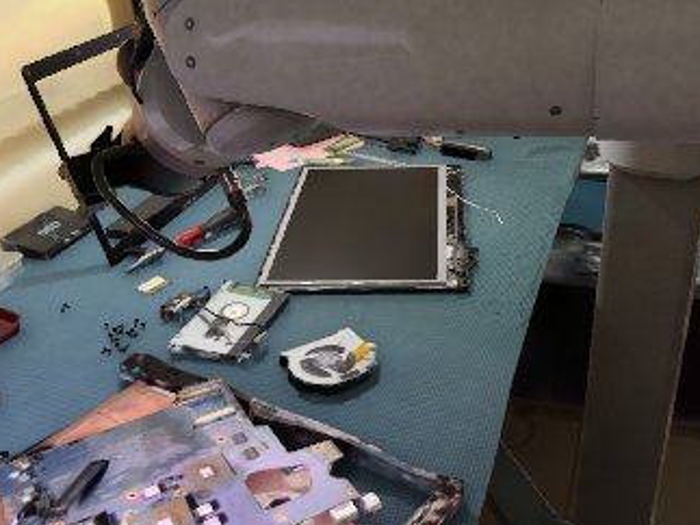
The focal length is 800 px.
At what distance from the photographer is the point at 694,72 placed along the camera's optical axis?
0.339 meters

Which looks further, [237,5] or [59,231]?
[59,231]

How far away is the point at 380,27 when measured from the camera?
37.0cm

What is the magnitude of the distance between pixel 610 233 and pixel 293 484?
46.3 cm

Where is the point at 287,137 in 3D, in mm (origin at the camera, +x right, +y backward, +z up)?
(-34, -447, 69)

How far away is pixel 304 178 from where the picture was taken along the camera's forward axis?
1063mm

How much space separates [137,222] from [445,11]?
0.237 metres

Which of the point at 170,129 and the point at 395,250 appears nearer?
the point at 170,129

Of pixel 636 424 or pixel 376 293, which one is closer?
pixel 376 293

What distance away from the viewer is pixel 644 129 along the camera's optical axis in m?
0.367

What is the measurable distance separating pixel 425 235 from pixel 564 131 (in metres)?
0.511

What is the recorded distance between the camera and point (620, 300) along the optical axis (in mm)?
872

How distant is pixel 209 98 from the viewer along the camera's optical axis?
0.410 m

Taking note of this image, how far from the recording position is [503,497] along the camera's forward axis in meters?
1.408

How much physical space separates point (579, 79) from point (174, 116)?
24.6cm

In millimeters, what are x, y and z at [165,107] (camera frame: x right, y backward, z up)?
(-109, -487, 92)

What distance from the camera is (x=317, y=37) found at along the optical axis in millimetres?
381
